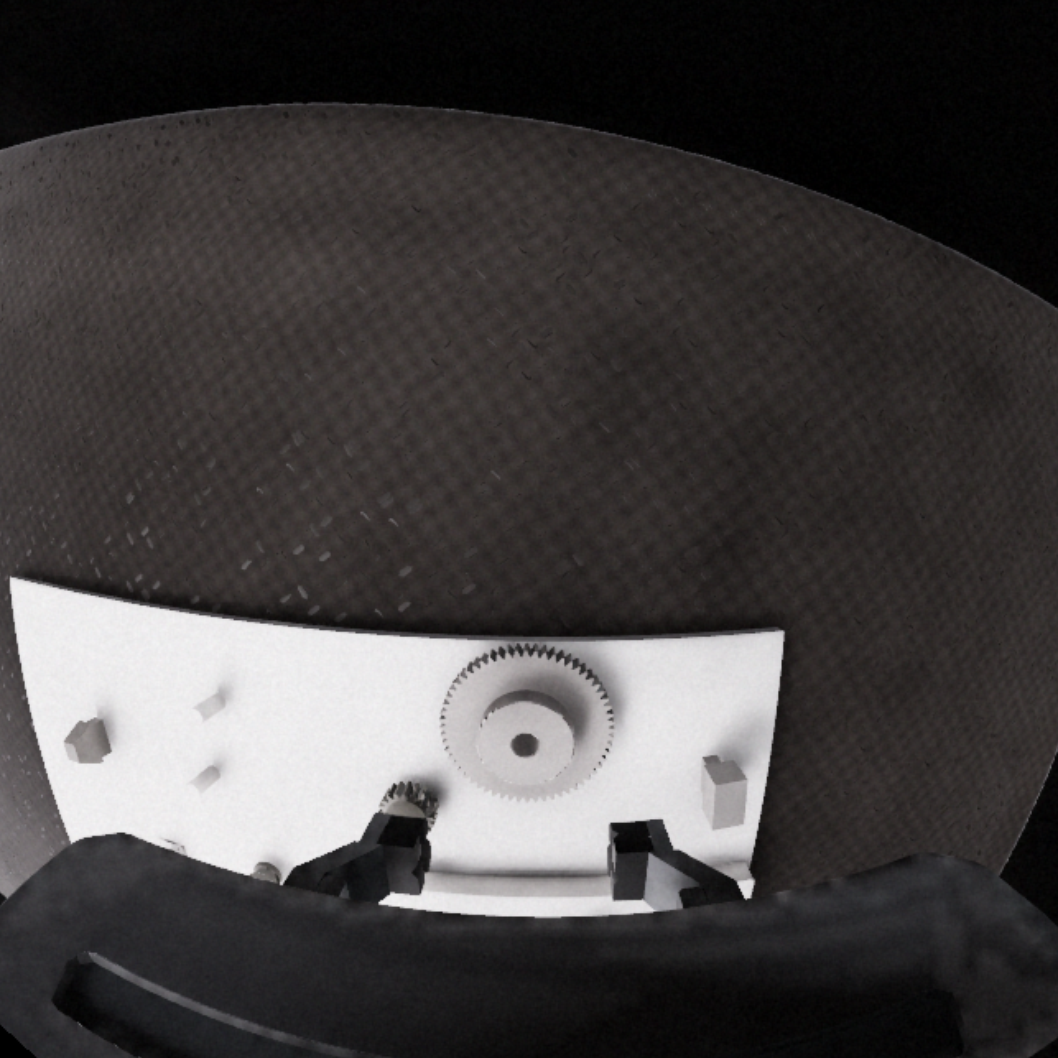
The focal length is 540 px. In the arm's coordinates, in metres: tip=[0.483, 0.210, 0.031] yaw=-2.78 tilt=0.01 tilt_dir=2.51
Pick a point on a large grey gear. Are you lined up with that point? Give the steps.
Large grey gear: pixel (522, 695)
Where the gripper would land: (523, 773)
Offset right in the image ≈ 0.000 m
Offset up in the image ≈ 0.028 m
Image right, in the arm's axes = (cos(yaw), sin(yaw)) = (cos(-2.78), sin(-2.78)) = (-0.935, -0.354)
Image up, in the arm's axes = (-sin(yaw), cos(yaw)) = (0.354, -0.935)
Move = offset right × image right + offset up × image up = 0.000 × (-0.935, -0.354) + 0.028 × (0.354, -0.935) = (0.010, -0.026) m
Target = tip + move = (0.483, 0.210) + (0.010, -0.026) = (0.493, 0.184) m
Length of the move = √(0.010² + (-0.026)²) = 0.028 m
Lined up (within 0.02 m)? 0.028 ≥ 0.02, so no
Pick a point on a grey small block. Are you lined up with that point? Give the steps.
Grey small block: pixel (716, 790)
Where the gripper would land: (523, 773)
Offset right in the image ≈ 0.067 m
Offset up in the image ≈ -0.008 m
Image right, in the arm's axes = (cos(yaw), sin(yaw)) = (cos(-2.78), sin(-2.78)) = (-0.935, -0.354)
Image up, in the arm's axes = (-sin(yaw), cos(yaw)) = (0.354, -0.935)
Move = offset right × image right + offset up × image up = 0.067 × (-0.935, -0.354) + (-0.008) × (0.354, -0.935) = (-0.065, -0.016) m
Target = tip + move = (0.483, 0.210) + (-0.065, -0.016) = (0.418, 0.194) m
Length of the move = √((-0.065)² + (-0.016)²) = 0.067 m
Lined up (within 0.02 m)? 0.067 ≥ 0.02, so no
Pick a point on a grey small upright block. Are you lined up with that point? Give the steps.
Grey small upright block: pixel (96, 741)
Where the gripper would land: (523, 773)
Offset right in the image ≈ -0.211 m
Offset up in the image ≈ -0.030 m (measured parallel to the ground, though from here the point appears above the landing spot)
Image right, in the arm's axes = (cos(yaw), sin(yaw)) = (cos(-2.78), sin(-2.78)) = (-0.935, -0.354)
Image up, in the arm's axes = (-sin(yaw), cos(yaw)) = (0.354, -0.935)
Move = offset right × image right + offset up × image up = -0.211 × (-0.935, -0.354) + (-0.030) × (0.354, -0.935) = (0.187, 0.103) m
Target = tip + move = (0.483, 0.210) + (0.187, 0.103) = (0.670, 0.313) m
Length of the move = √(0.187² + 0.103²) = 0.213 m
Lined up (within 0.02 m)? 0.213 ≥ 0.02, so no
